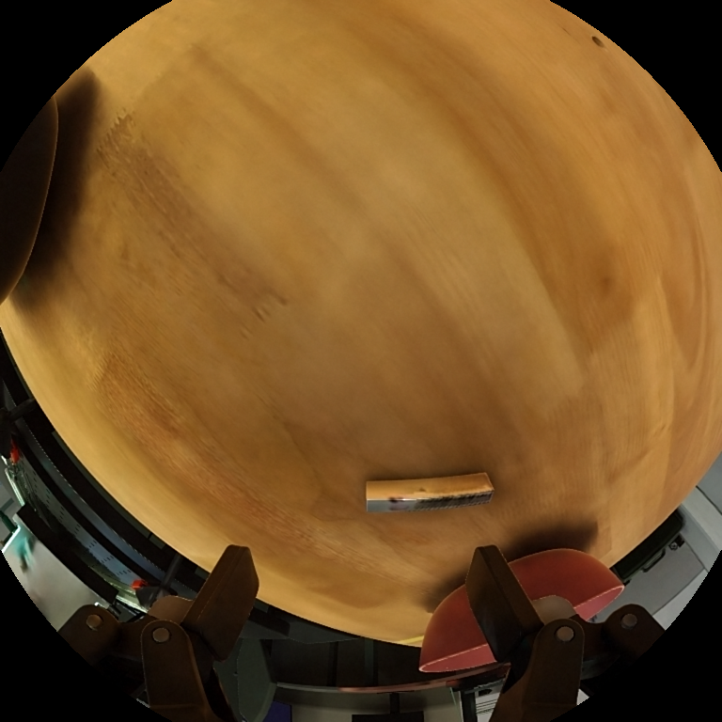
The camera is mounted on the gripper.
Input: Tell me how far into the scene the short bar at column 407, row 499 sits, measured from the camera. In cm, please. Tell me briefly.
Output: Roughly 10.7 cm from the viewpoint.
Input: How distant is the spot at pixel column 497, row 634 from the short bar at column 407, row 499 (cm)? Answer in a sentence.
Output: I get 6.8 cm.
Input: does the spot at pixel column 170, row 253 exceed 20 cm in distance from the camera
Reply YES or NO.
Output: NO
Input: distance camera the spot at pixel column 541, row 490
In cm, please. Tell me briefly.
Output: Depth: 12.5 cm.
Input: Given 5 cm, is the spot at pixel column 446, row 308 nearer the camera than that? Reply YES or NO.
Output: NO
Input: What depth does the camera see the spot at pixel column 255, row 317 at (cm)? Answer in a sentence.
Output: The camera is 9.4 cm from the spot at pixel column 255, row 317.
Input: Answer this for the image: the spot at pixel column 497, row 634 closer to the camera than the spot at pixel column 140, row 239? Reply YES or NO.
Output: YES
